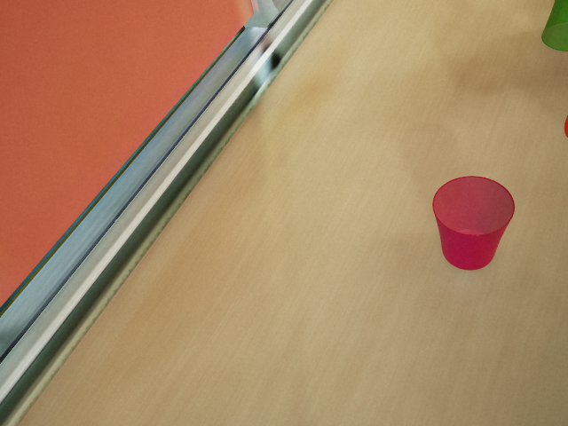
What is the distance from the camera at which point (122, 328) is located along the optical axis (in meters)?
0.593

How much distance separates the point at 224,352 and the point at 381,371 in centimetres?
17.1

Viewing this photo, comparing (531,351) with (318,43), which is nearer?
(531,351)

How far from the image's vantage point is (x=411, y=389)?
1.555 ft

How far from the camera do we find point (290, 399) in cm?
49.4

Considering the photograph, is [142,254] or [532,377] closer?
[532,377]

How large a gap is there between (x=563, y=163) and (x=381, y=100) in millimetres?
266

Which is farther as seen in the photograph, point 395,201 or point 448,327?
point 395,201

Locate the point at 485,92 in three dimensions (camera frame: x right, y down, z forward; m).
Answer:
(0.288, -0.173, 0.705)

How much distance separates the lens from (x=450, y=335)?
497mm

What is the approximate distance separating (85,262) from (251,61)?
423mm

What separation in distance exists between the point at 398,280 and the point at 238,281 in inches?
7.46

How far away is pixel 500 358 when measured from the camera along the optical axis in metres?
0.472

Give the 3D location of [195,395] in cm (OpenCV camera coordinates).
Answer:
(-9.3, 19.3, 51.9)

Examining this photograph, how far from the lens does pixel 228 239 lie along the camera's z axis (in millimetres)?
643

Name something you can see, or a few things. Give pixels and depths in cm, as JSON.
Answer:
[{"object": "pink plastic cup", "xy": [480, 217], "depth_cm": 54.5}]

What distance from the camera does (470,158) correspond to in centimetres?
63.5

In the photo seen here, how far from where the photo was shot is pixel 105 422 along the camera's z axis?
524 mm
